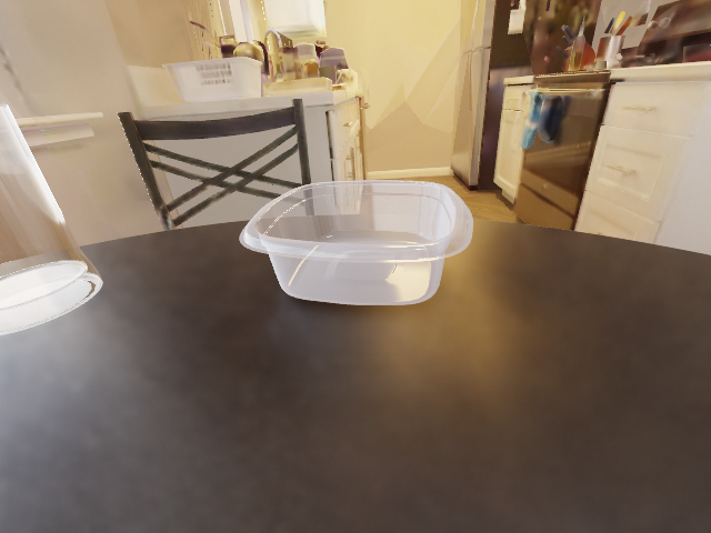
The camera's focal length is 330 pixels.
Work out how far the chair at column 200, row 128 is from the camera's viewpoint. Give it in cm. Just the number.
90.4
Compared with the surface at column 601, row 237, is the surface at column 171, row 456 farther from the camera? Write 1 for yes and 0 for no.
0
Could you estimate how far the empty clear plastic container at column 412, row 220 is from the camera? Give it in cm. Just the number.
34.2
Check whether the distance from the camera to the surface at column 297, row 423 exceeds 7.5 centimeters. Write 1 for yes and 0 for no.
1
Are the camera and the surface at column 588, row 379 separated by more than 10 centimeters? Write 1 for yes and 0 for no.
1
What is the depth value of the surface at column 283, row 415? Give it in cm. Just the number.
16.5
